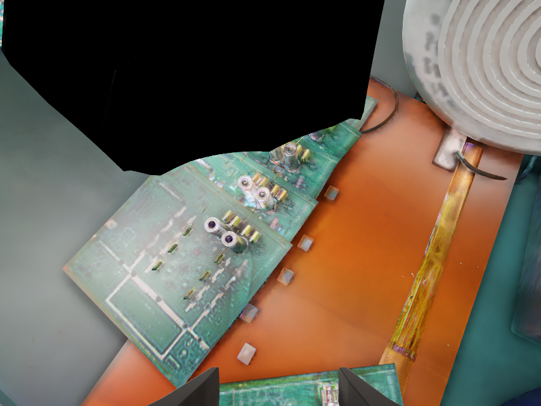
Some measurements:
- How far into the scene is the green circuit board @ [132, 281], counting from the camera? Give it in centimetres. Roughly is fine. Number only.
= 21
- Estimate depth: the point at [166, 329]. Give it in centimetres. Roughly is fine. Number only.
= 20
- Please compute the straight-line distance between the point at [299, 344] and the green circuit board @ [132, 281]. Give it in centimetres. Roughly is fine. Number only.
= 13
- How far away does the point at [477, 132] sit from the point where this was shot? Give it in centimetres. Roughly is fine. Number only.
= 22
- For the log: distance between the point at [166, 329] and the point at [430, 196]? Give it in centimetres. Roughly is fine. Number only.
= 23
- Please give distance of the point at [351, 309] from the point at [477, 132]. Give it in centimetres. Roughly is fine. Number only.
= 18
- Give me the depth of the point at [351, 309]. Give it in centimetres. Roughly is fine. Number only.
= 21
